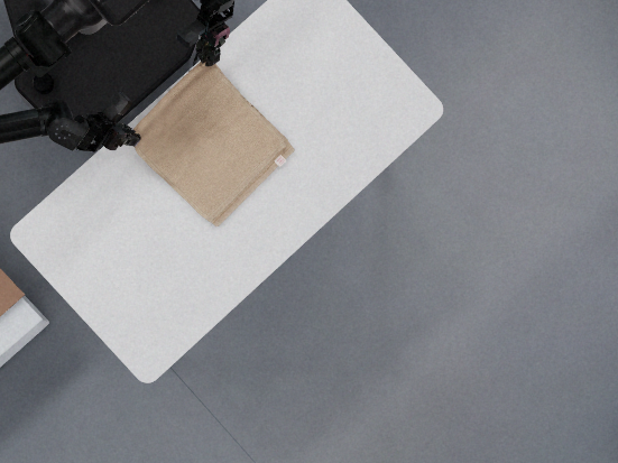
Give the depth of the beige towel located at (x=201, y=138) relative to the camera. In m, please. Tell me briefly.
Answer:
Close to 4.49 meters.
need distance the beige towel located at (x=201, y=138) to pixel (x=414, y=42)
In m, please. Tell me briefly.
Answer:
About 1.20 meters, straight-line.
What is the distance between the camera and pixel (x=85, y=369)? In m, please. Tell me briefly.
Answer:
Close to 5.21 meters.
depth from camera for pixel (x=591, y=52)
In m, please. Tell me briefly.
Answer:
About 5.46 meters from the camera.
Would pixel (x=203, y=0) be farther from the viewpoint than pixel (x=414, y=42)? Answer yes or no.
Answer:
no
